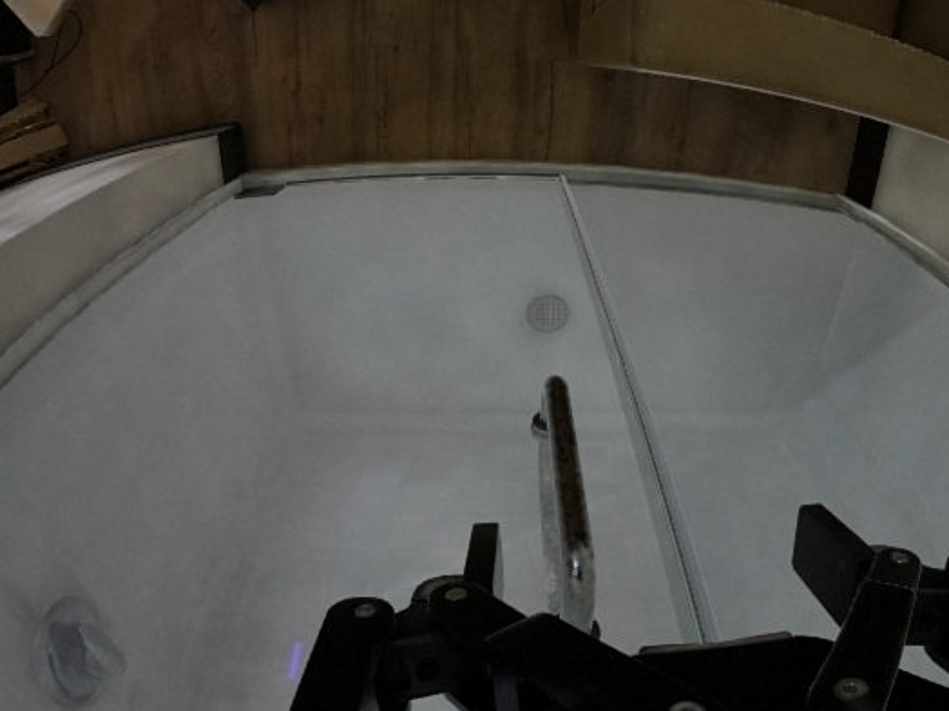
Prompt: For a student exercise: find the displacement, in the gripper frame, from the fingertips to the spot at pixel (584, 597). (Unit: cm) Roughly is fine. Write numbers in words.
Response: one centimetre left, nine centimetres down, ten centimetres forward

